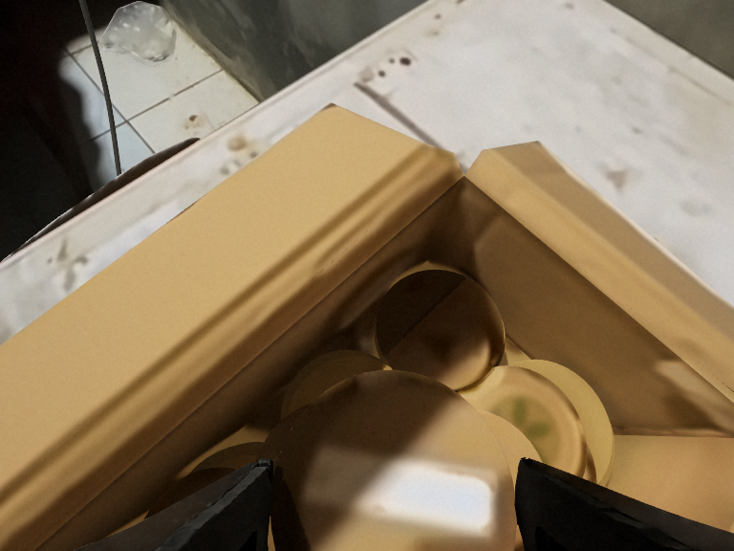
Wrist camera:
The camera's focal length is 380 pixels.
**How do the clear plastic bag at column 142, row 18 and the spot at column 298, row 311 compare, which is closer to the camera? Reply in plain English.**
That's the spot at column 298, row 311.

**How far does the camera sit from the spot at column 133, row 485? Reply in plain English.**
124mm, roughly.

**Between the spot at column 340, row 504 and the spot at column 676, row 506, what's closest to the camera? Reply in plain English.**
The spot at column 340, row 504, by the look of it.

